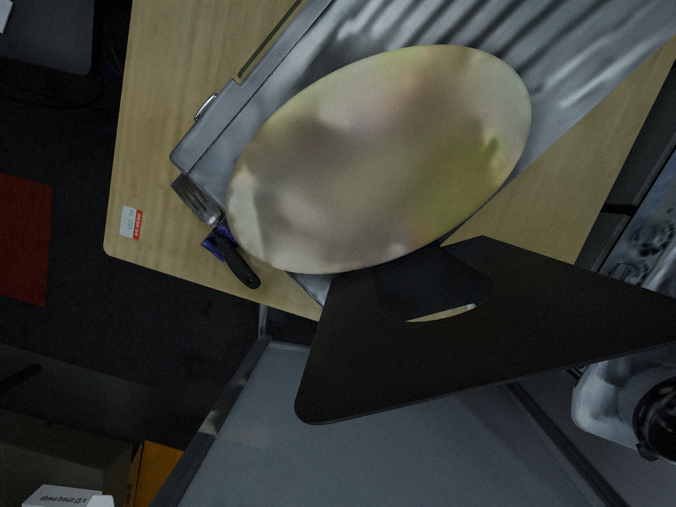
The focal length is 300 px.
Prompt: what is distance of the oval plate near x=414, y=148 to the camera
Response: 201 millimeters.

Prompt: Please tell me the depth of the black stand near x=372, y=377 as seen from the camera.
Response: 95 millimeters.

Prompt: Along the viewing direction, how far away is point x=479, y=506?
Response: 701 millimeters.

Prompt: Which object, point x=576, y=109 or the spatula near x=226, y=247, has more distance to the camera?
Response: The spatula near x=226, y=247.

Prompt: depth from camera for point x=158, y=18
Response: 442 millimeters.

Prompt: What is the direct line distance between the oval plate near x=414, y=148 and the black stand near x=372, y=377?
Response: 158 millimeters.

